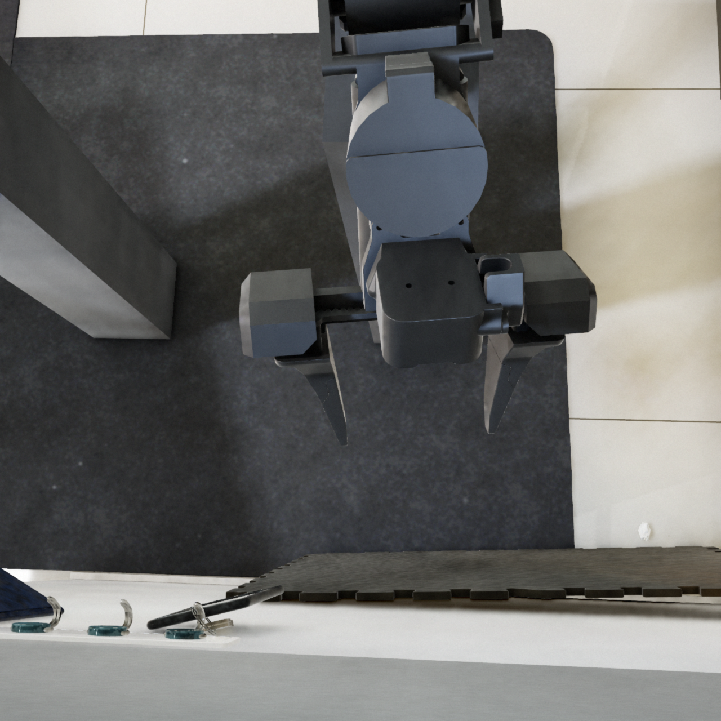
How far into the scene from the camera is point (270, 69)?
176.7cm

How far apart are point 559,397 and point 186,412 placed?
2.104ft

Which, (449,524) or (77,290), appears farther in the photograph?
(449,524)

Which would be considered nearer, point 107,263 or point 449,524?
point 107,263

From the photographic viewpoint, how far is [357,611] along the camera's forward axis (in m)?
0.884

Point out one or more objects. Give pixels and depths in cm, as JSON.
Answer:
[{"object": "black mat", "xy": [690, 577], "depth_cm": 104.8}]

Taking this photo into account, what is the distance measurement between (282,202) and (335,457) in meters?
0.474

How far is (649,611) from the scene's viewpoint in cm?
109.8

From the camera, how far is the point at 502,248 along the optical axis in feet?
5.452

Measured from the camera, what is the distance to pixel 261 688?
0.355 metres

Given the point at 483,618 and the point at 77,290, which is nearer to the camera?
the point at 483,618

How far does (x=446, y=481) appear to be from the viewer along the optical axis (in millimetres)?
1584

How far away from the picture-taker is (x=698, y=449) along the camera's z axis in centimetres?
156.9

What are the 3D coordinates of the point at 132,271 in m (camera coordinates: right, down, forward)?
(-0.350, -0.136, 1.451)

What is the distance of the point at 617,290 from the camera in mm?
1635

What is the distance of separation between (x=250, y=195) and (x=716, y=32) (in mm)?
900

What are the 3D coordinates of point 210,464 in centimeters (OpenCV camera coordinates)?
(-25.6, 17.8, 161.9)

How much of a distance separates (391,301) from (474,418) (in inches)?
46.80
